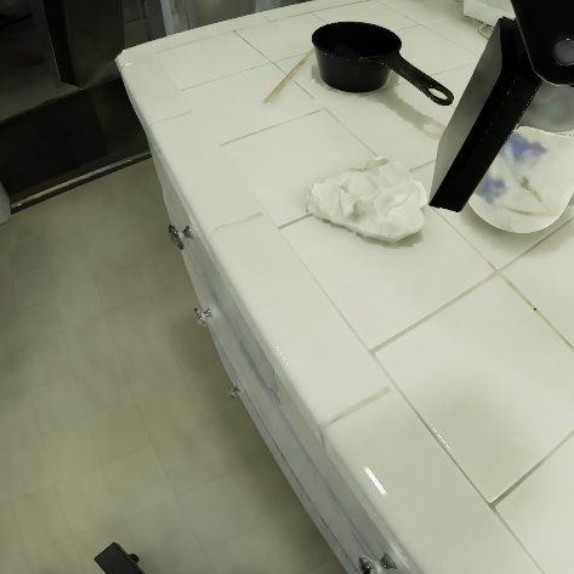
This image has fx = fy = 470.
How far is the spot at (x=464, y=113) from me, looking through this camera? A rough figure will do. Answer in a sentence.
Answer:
By my estimate, the spot at (x=464, y=113) is 0.08m from the camera.
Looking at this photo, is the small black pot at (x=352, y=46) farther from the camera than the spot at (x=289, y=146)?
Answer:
Yes.
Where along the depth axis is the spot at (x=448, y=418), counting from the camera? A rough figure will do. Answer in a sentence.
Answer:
Along the camera's viewing axis, the spot at (x=448, y=418) is 0.24m out.
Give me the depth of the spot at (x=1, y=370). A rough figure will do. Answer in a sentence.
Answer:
In camera coordinates, the spot at (x=1, y=370) has a depth of 1.27m.
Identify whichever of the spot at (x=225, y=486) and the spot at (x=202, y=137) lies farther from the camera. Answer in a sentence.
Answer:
Comparing the spot at (x=202, y=137) and the spot at (x=225, y=486), the more distant object is the spot at (x=225, y=486).
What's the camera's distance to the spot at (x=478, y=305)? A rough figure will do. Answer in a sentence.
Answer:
The distance from the camera to the spot at (x=478, y=305) is 0.28m.
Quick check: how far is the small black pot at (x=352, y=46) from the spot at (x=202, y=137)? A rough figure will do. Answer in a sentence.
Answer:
The distance separating the small black pot at (x=352, y=46) and the spot at (x=202, y=137) is roughly 0.20m.
